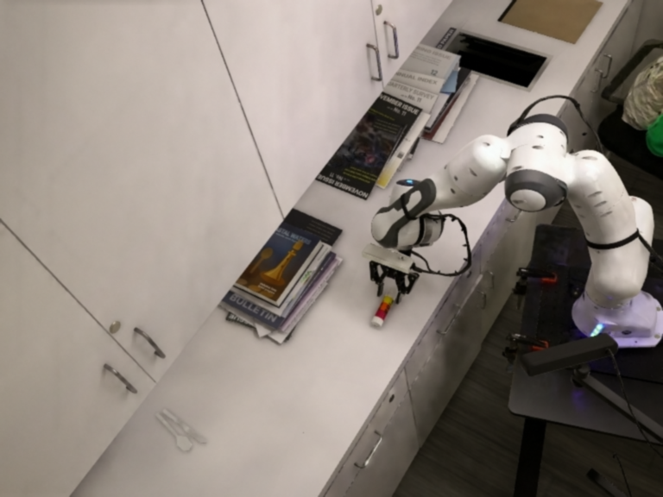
Input: what depth is the surface at column 340, row 263 at
Roughly is fine. Reply in plain English.
Output: 210cm or so.
Input: i need the depth for the drawer at column 391, row 396
Roughly is fine. Reply in plain English.
Output: About 194cm.
Input: What distance separates the paper glue at column 384, row 305 from the camera? Roughly is fine. Reply in plain English.
Output: I'd estimate 197cm.
Input: What depth does the camera see the grey magazine at column 420, row 82 at? Roughly is fine. Reply in plain English.
Output: It's 231cm away.
Input: Which is farther away in this picture, the surface at column 313, row 460 or the surface at column 77, row 39? Reply in plain English.
Output: The farther one is the surface at column 313, row 460.
Input: Tell me the distance from the camera to the surface at column 582, row 124. Roughly is fine. Reply in plain English.
Output: About 267cm.
